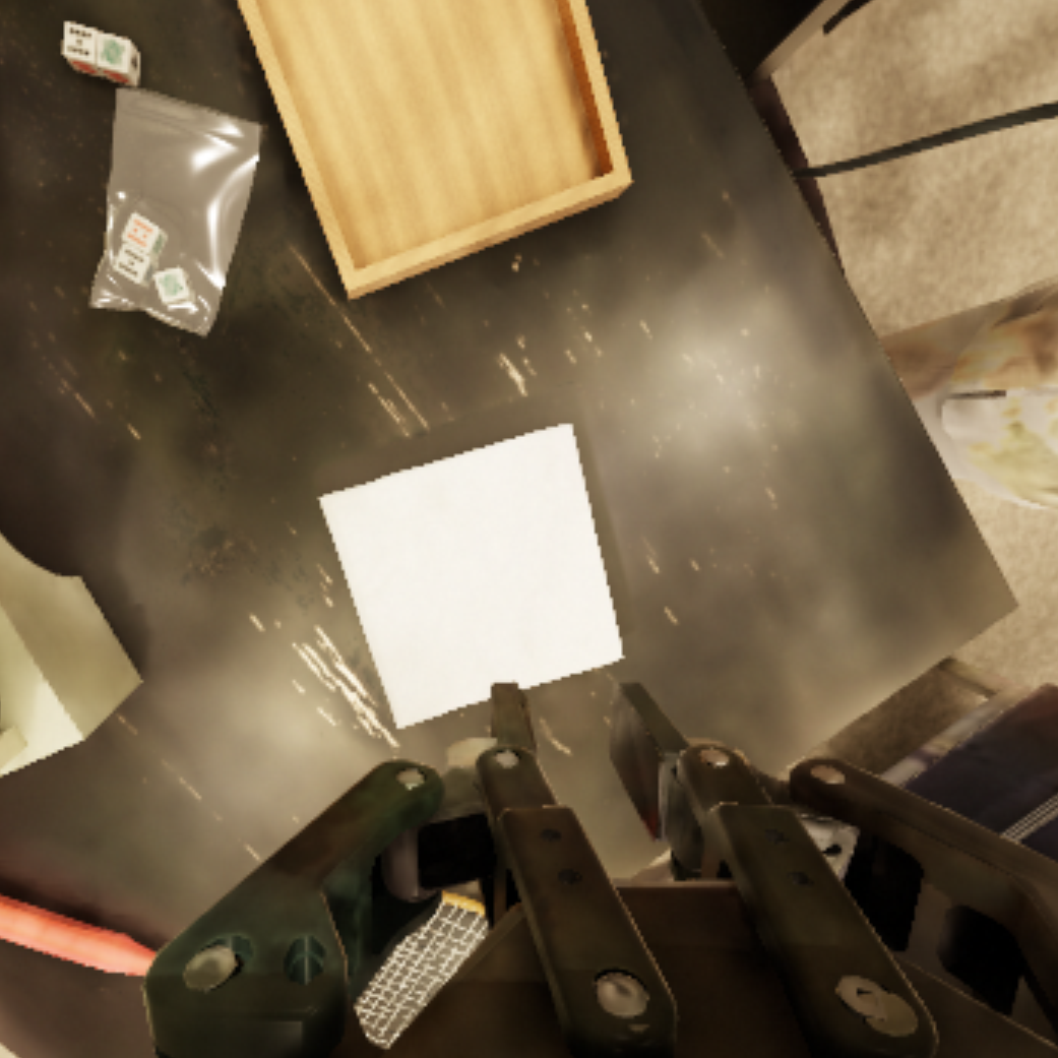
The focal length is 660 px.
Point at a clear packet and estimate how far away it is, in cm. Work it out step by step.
Location: (157, 257)
Opposite edges: (141, 307), (192, 104)
Apparent span = sqrt((192 - 141)^2 + (307 - 104)^2) = 209 px
Real span: about 11.0 cm
Distance = focal length * real span / apparent span = 660 * 11.0 / 209 = 34.7 cm
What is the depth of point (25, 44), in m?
0.353
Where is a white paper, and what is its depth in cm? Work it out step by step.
Location: (449, 547)
Opposite edges: (358, 612), (597, 539)
Apparent span = sqrt((597 - 358)^2 + (612 - 539)^2) = 250 px
Real span: about 16.6 cm
Distance = focal length * real span / apparent span = 660 * 16.6 / 250 = 43.8 cm
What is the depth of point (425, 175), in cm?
37.6
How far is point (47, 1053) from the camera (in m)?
0.502
